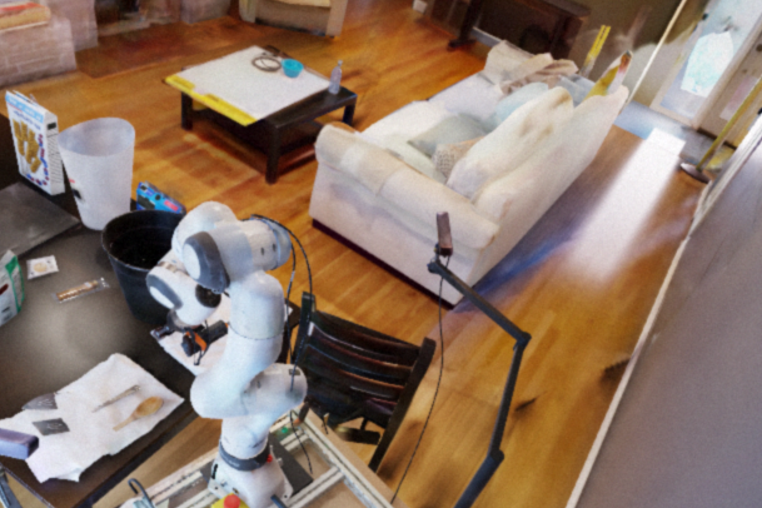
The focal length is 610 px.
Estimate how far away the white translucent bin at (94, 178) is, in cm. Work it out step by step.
Actual size ≈ 20.0 cm
Edge pixels: (70, 183), (132, 162)
Size in pixels = √((132 - 70)² + (183 - 162)²) = 65 px
Depth = focal length · actual size / size in pixels = 610 · 20.0 / 65 = 187.7 cm
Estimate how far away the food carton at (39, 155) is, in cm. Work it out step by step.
Actual size ≈ 31.4 cm
Edge pixels: (29, 98), (46, 191)
Size in pixels = √((46 - 29)² + (191 - 98)²) = 95 px
Depth = focal length · actual size / size in pixels = 610 · 31.4 / 95 = 201.6 cm
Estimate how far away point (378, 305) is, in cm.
331.3
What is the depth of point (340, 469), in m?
1.658
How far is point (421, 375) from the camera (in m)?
1.836
